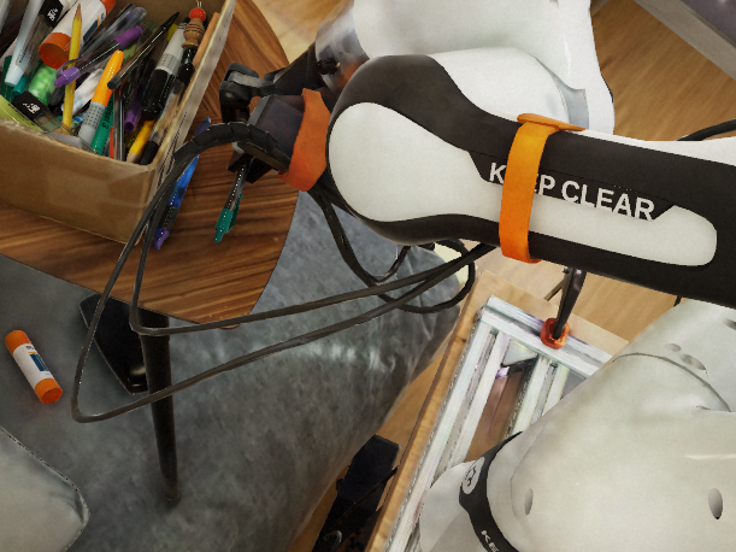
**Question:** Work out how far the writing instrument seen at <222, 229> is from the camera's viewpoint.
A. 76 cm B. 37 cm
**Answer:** A

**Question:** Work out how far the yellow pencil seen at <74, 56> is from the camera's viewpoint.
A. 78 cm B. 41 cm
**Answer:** A

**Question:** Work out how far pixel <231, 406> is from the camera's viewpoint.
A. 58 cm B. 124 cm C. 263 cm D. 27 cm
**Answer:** B

